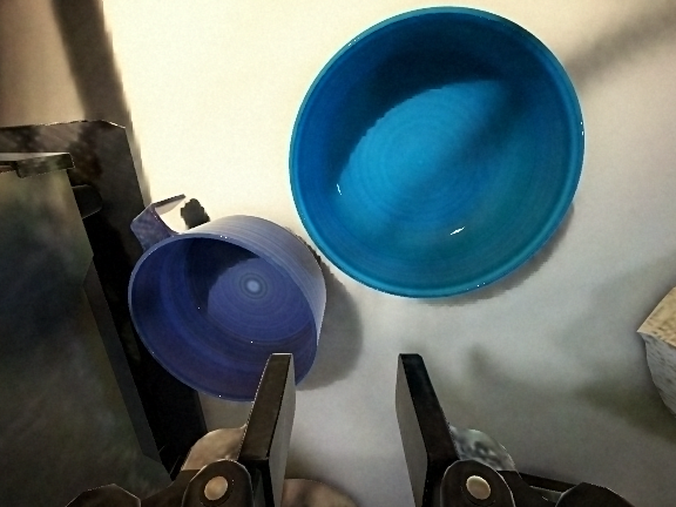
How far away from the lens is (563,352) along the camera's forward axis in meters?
0.212

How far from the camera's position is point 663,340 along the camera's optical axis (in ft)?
0.596

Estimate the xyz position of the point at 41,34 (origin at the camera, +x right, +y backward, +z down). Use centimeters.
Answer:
(-16.4, -19.1, -12.1)

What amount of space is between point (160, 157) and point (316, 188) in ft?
0.348

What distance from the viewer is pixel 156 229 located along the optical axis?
0.584ft

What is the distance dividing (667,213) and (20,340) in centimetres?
32.4

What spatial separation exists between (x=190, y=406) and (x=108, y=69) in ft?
0.803

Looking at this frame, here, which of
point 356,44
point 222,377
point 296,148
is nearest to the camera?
point 356,44

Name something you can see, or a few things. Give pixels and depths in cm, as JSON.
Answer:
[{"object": "bright blue bowl", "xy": [460, 144], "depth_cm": 17.1}, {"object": "dark blue cup", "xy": [245, 283], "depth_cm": 22.8}]

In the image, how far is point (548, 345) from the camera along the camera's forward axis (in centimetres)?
21.2

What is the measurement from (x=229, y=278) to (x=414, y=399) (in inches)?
6.69

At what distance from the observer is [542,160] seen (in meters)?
0.151

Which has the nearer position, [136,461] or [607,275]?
[607,275]

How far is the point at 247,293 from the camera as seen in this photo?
0.757ft

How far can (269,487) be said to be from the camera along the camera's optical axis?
2.91 inches

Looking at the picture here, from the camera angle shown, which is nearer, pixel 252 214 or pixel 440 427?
pixel 440 427

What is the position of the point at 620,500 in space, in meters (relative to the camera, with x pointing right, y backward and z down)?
(0.049, -0.060, 0.043)

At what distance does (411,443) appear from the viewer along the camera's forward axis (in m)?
0.087
